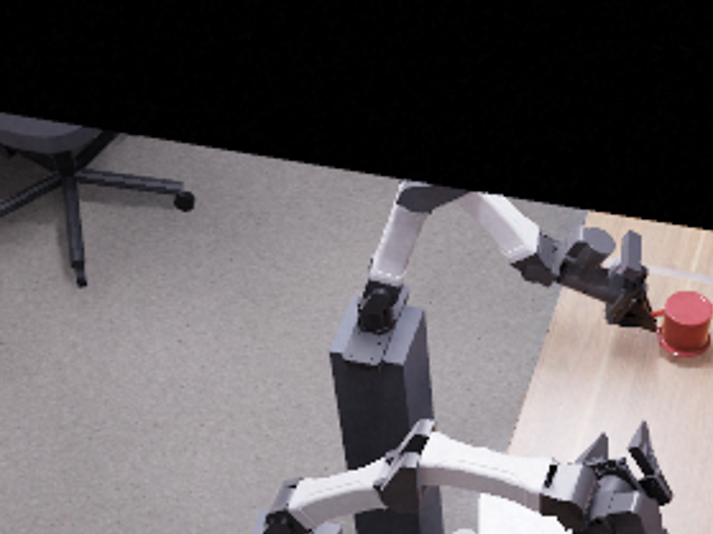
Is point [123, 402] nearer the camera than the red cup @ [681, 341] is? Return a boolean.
False
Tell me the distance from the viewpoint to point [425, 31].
121cm
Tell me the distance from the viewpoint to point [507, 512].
284cm
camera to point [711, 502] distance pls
284cm
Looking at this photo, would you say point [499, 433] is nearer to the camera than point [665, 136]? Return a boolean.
False
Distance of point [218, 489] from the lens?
403cm
